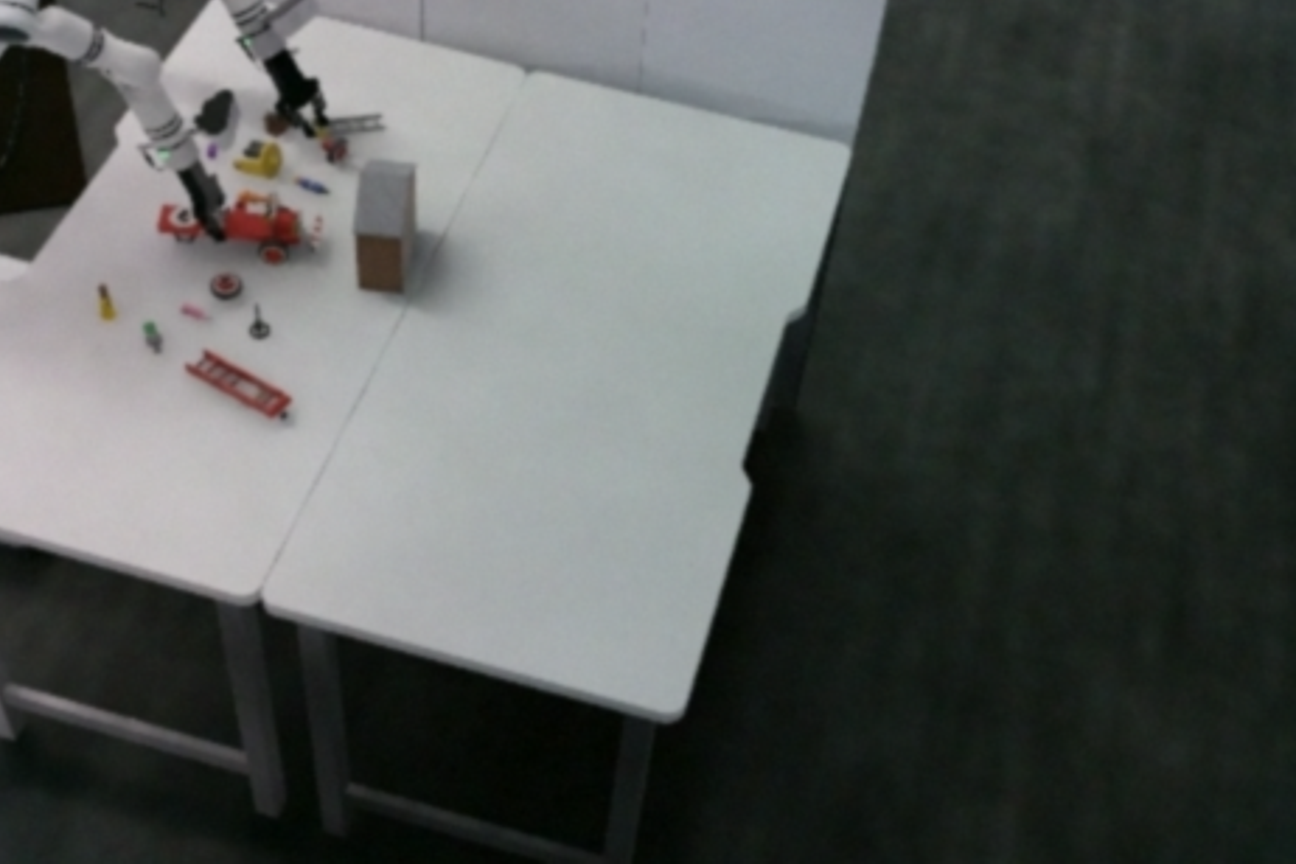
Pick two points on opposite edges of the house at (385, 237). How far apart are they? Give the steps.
Physical size: about 20.2 cm
Opposite edges: (385, 160), (385, 291)
Size in pixels = 291 - 160 = 131 px
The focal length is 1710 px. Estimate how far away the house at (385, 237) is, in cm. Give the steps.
Distance from the camera = focal length * physical size / size in pixels = 1710 * 20.2 / 131 = 263.7 cm
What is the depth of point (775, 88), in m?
2.987
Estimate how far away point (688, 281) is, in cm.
276.8
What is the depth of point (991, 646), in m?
3.273
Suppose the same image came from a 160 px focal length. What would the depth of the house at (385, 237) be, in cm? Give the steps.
Distance from the camera = focal length * physical size / size in pixels = 160 * 20.2 / 131 = 24.7 cm
